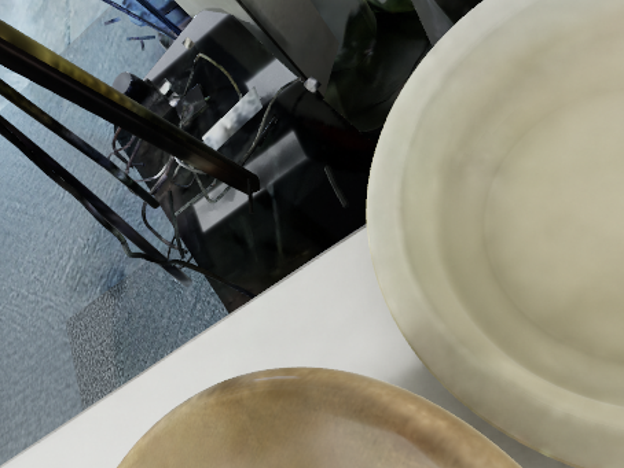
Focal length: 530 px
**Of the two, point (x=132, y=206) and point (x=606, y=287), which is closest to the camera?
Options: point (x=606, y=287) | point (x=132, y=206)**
point (x=606, y=287)

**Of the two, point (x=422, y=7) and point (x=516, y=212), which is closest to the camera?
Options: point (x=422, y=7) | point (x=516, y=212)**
point (x=516, y=212)

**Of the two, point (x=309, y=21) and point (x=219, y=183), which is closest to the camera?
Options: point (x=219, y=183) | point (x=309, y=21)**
point (x=219, y=183)

